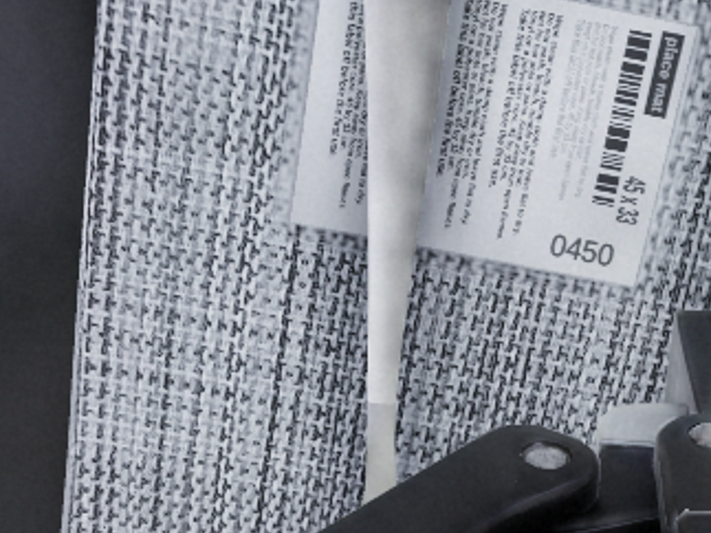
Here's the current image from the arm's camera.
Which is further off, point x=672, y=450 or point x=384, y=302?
Point x=384, y=302
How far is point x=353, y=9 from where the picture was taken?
About 192 millimetres
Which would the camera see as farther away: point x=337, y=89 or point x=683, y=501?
Point x=337, y=89
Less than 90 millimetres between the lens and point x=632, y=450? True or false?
False
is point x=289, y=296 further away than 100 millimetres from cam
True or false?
True
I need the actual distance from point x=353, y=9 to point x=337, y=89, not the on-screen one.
About 13 millimetres
